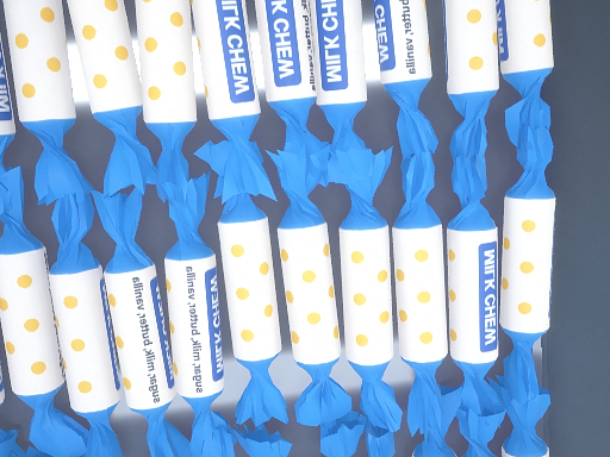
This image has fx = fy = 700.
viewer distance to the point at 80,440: 0.169 meters
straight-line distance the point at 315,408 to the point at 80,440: 0.058 meters
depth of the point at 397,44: 0.160 meters
